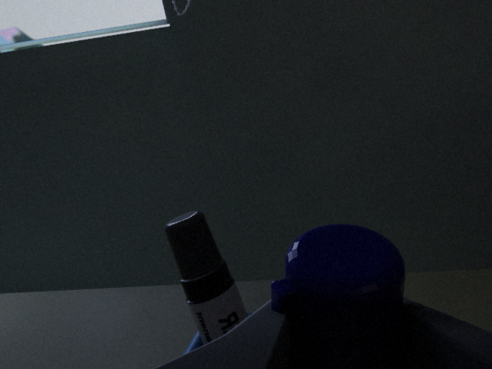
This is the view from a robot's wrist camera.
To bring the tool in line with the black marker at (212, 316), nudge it left.
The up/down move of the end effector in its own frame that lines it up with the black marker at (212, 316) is 2.7 centimeters down.
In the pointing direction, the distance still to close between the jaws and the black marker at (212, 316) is 4.8 centimeters.
